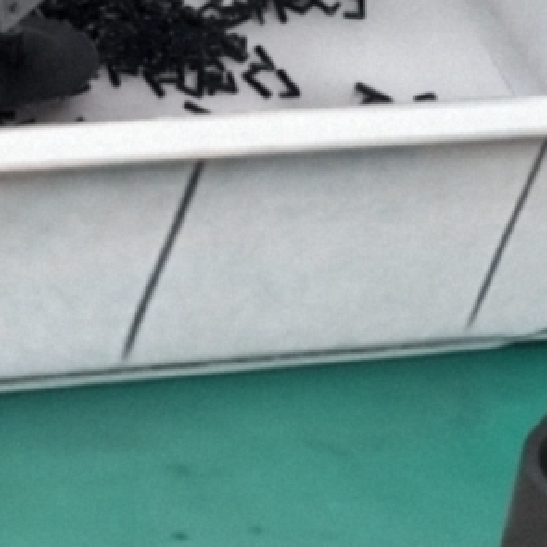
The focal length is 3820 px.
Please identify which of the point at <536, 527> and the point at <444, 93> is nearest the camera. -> the point at <536, 527>
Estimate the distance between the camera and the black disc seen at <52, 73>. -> 4.5 ft
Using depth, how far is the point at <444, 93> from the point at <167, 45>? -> 0.3 ft
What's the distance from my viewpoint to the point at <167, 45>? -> 4.6 ft
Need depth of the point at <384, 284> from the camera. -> 4.2 ft
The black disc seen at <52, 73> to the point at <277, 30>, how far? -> 0.3 ft
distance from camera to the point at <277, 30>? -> 4.7 ft
